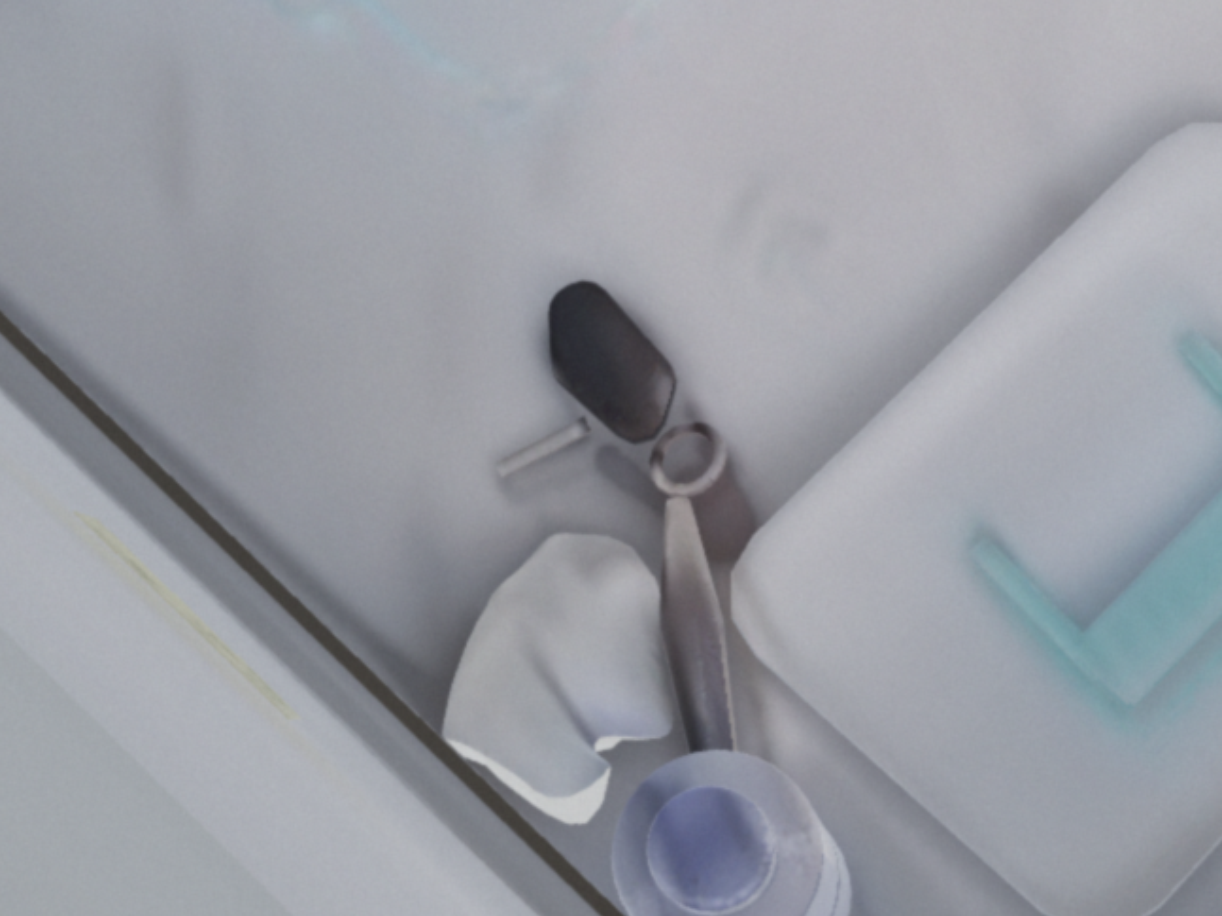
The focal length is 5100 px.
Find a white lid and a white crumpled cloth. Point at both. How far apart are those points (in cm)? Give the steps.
White lid: pixel (1086, 514), depth ≈ 172.4 cm
White crumpled cloth: pixel (554, 618), depth ≈ 173.0 cm
Difference across the image ≈ 18.3 cm
Depth difference = 173.0 - 172.4 = 0.6 cm
Distance = √(difference across the image² + depth difference²) = √(18.3² + 0.6²) = 18.3 cm
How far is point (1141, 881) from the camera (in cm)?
170.4
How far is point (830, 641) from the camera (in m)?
1.73
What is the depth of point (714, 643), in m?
1.72
